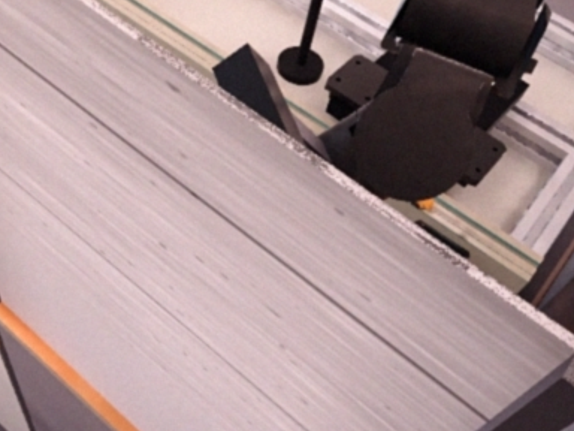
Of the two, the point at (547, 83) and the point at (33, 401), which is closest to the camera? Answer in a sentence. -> In the comparison between the point at (547, 83) and the point at (33, 401), the closer to the camera is the point at (33, 401).
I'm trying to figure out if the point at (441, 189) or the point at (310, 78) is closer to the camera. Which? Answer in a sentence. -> For the point at (441, 189) versus the point at (310, 78), closer to the camera is the point at (441, 189).
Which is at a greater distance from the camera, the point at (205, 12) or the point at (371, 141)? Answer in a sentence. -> Of the point at (205, 12) and the point at (371, 141), the more remote from the camera is the point at (205, 12).
